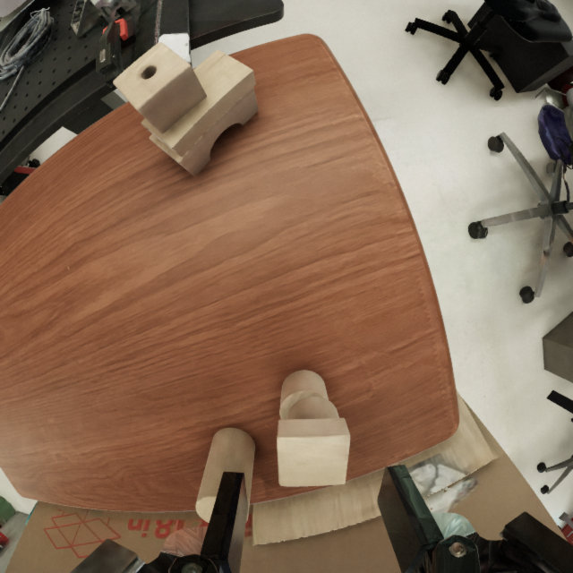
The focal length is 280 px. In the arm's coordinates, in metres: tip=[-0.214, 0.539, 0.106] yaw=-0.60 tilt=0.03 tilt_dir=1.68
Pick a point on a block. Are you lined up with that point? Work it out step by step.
Block: pixel (307, 440)
Spot straight below the gripper: (311, 460)
Gap right in the image ≈ -0.002 m
Gap up in the image ≈ 0.011 m
Image right, in the arm's axes = (cos(yaw), sin(yaw)) = (cos(-0.60), sin(-0.60)) = (0.825, -0.565)
Image up, in the arm's axes = (-sin(yaw), cos(yaw)) = (0.565, 0.825)
Move = gap right × image right + gap up × image up = -0.002 × (0.825, -0.565) + 0.011 × (0.565, 0.825) = (0.005, 0.010) m
New position = tip + move = (-0.214, 0.539) + (0.005, 0.010) = (-0.209, 0.549) m
Distance to move = √(0.005² + 0.010²) = 0.011 m
Lined up (within 0.02 m)? 0.011 < 0.02, so yes
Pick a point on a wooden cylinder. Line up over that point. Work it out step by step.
Wooden cylinder: pixel (309, 380)
Spot straight below the gripper: (311, 460)
Gap right in the image ≈ 0.002 m
Gap up in the image ≈ 0.013 m
Image right, in the arm's axes = (cos(yaw), sin(yaw)) = (cos(-0.60), sin(-0.60)) = (0.825, -0.565)
Image up, in the arm's axes = (-sin(yaw), cos(yaw)) = (0.565, 0.825)
Move = gap right × image right + gap up × image up = 0.002 × (0.825, -0.565) + 0.013 × (0.565, 0.825) = (0.009, 0.010) m
New position = tip + move = (-0.214, 0.539) + (0.009, 0.010) = (-0.205, 0.549) m
Distance to move = √(0.009² + 0.010²) = 0.013 m
Lined up to begin with (within 0.02 m)? 0.013 < 0.02, so yes
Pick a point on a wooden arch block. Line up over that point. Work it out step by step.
Wooden arch block: pixel (232, 115)
Spot straight below the gripper: (311, 460)
Gap right in the image ≈ -0.043 m
Gap up in the image ≈ 0.167 m
Image right, in the arm's axes = (cos(yaw), sin(yaw)) = (cos(-0.60), sin(-0.60)) = (0.825, -0.565)
Image up, in the arm's axes = (-sin(yaw), cos(yaw)) = (0.565, 0.825)
Move = gap right × image right + gap up × image up = -0.043 × (0.825, -0.565) + 0.167 × (0.565, 0.825) = (0.059, 0.162) m
New position = tip + move = (-0.214, 0.539) + (0.059, 0.162) = (-0.155, 0.701) m
Distance to move = √(0.059² + 0.162²) = 0.172 m
Lined up to begin with (within 0.02 m)? 0.172 ≥ 0.02, so no
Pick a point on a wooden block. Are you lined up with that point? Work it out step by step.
Wooden block: pixel (220, 92)
Spot straight below the gripper: (311, 460)
Gap right in the image ≈ -0.044 m
Gap up in the image ≈ 0.169 m
Image right, in the arm's axes = (cos(yaw), sin(yaw)) = (cos(-0.60), sin(-0.60)) = (0.825, -0.565)
Image up, in the arm's axes = (-sin(yaw), cos(yaw)) = (0.565, 0.825)
Move = gap right × image right + gap up × image up = -0.044 × (0.825, -0.565) + 0.169 × (0.565, 0.825) = (0.059, 0.164) m
New position = tip + move = (-0.214, 0.539) + (0.059, 0.164) = (-0.155, 0.703) m
Distance to move = √(0.059² + 0.164²) = 0.174 m
Lined up (within 0.02 m)? 0.174 ≥ 0.02, so no
